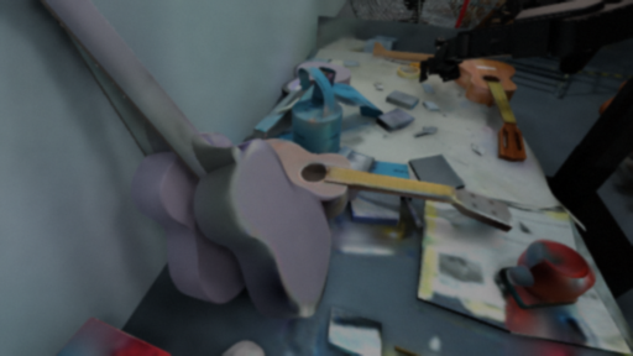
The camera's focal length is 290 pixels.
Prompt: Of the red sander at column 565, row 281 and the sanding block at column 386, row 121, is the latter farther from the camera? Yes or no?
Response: Yes

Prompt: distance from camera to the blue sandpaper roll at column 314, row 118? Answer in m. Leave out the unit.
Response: 0.733

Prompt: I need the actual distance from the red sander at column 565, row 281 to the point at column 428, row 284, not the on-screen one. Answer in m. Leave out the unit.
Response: 0.203

